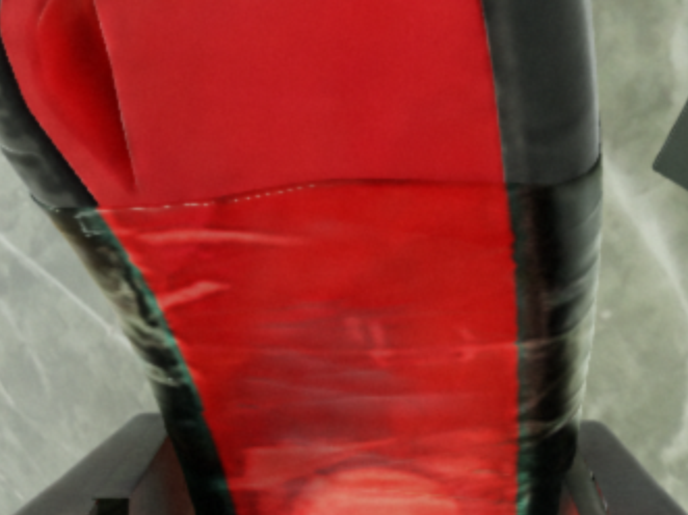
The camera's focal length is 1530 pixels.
Question: Depth estimate for the red utility knife at (373, 366), please. In centimeters, please.
Answer: 11.3 cm

Question: Range to the spot at (59, 187), in centimeters?
Answer: 10.1 cm

Question: Tell me how far into the scene the spot at (67, 439) sits, measured from the camera. In centimeters, please.
Answer: 38.0 cm

Question: I need to know if the spot at (152, 77) is closer than 7 cm to the camera. (yes/no)
Answer: no

Question: Report the depth value at the spot at (358, 231). In centimeters, please.
Answer: 10.2 cm

Question: Estimate the extra distance from the camera to the spot at (464, 489) compared with the spot at (379, 154). In centimeters, please.
Answer: 2.8 cm

Question: Camera distance of the spot at (154, 337), in centimeters?
Answer: 11.2 cm

